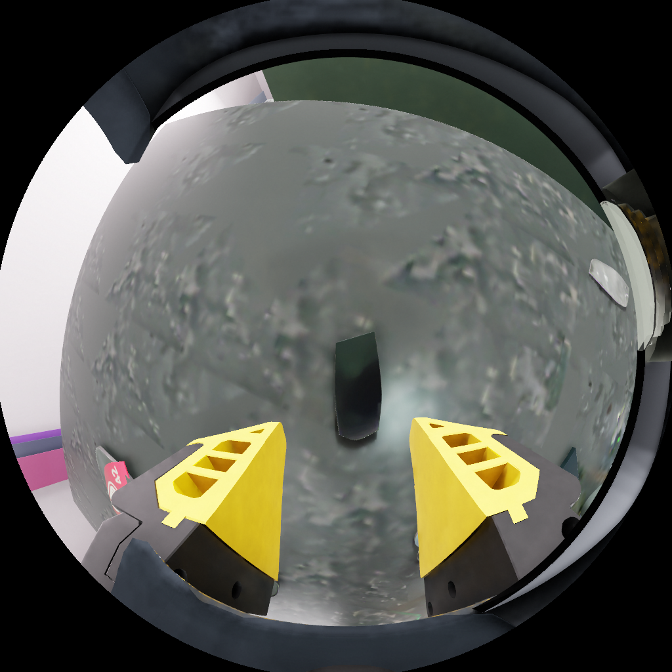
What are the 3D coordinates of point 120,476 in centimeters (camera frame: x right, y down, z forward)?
(-22.5, 14.7, 13.9)

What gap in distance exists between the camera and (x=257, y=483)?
0.185 feet

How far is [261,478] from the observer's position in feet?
0.197

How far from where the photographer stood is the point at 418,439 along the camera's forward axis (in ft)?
0.257

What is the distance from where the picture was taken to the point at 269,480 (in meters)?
0.067

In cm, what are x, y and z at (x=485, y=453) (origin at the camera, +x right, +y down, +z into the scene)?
(4.4, 3.4, 5.3)

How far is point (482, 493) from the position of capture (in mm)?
34

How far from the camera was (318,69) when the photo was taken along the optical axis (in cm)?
24.8

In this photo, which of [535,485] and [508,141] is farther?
[508,141]

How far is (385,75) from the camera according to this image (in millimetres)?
233

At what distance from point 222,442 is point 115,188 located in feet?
4.662

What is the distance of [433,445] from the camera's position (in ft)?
0.200

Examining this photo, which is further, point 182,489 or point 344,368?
point 344,368

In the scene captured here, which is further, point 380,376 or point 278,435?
point 380,376

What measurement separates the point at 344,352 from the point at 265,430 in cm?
6.7

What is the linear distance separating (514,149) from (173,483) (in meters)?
0.613

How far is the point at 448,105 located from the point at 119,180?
4.544 feet

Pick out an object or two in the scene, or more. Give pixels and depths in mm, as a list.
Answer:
- black offcut (363, 390): 129 mm
